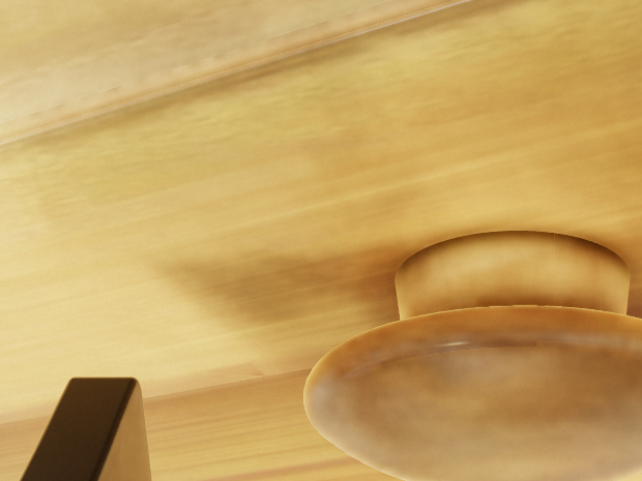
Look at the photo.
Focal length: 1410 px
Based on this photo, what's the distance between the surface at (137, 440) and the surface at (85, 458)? Around 1.5 cm
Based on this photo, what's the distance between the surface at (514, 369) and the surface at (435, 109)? Around 2.7 cm
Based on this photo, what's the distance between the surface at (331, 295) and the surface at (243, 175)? Around 3.1 cm
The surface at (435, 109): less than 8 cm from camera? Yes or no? No
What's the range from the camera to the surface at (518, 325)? Around 13.4 cm
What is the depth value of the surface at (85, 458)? Around 13.2 cm
